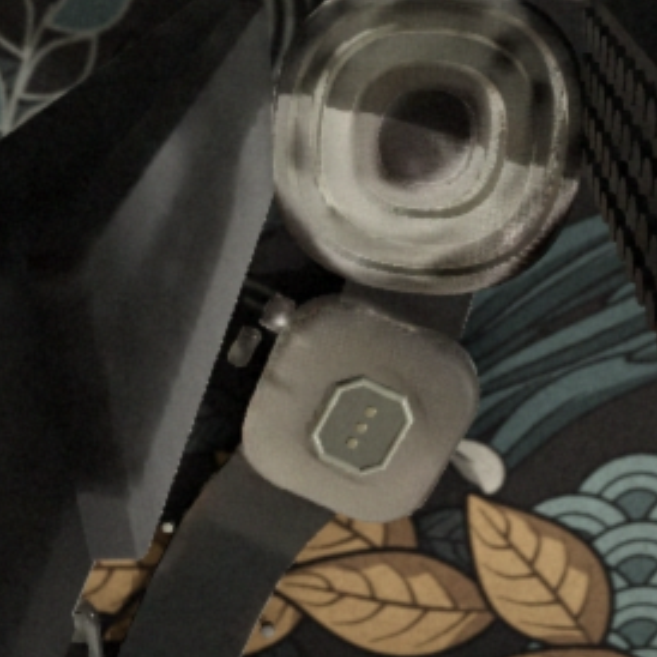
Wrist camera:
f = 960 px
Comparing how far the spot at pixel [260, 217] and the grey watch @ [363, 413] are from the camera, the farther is the grey watch @ [363, 413].
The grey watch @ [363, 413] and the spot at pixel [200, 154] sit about 8.0 cm from each other.
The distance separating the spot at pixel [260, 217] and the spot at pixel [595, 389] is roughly 7.9 cm.
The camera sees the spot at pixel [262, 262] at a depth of 14.8 cm.
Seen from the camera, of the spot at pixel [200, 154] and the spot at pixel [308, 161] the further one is the spot at pixel [308, 161].
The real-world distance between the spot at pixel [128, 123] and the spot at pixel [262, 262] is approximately 8.3 cm.
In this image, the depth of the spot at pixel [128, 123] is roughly 6.6 cm.
